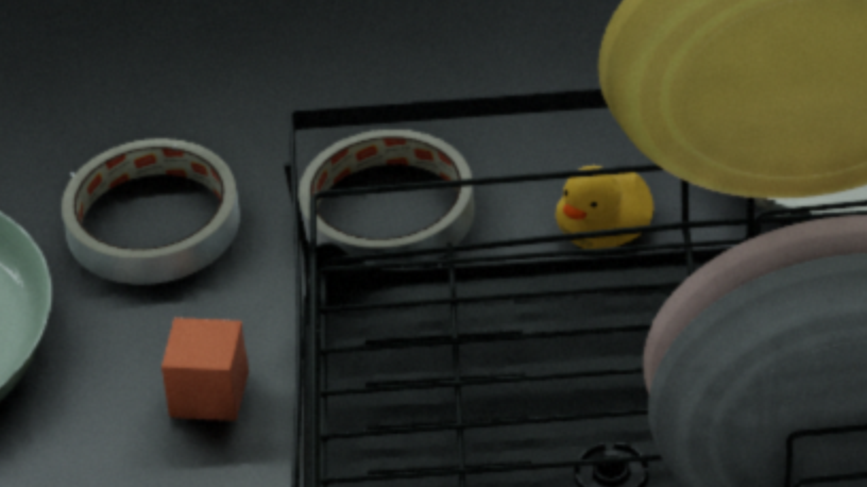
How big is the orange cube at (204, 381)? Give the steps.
Real size ≈ 4.9 cm
Opposite edges: (203, 418), (207, 319)
Size in the image = sqrt((207 - 203)^2 + (418 - 319)^2) = 99 px
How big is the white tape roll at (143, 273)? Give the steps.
Real size ≈ 9.1 cm
Opposite edges: (63, 224), (237, 199)
Size in the image = sqrt((237 - 63)^2 + (224 - 199)^2) = 176 px
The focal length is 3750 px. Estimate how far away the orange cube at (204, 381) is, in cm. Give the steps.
Distance = focal length * real size / size in the image = 3750 * 4.9 / 99 = 185.6 cm
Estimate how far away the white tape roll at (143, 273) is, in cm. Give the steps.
Distance = focal length * real size / size in the image = 3750 * 9.1 / 176 = 193.9 cm
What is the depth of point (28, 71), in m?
2.071
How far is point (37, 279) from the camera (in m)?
1.923
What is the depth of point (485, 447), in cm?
180.4
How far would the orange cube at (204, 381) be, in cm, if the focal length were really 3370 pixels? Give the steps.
Distance = focal length * real size / size in the image = 3370 * 4.9 / 99 = 166.8 cm
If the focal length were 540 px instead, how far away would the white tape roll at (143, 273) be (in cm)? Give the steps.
Distance = focal length * real size / size in the image = 540 * 9.1 / 176 = 27.9 cm
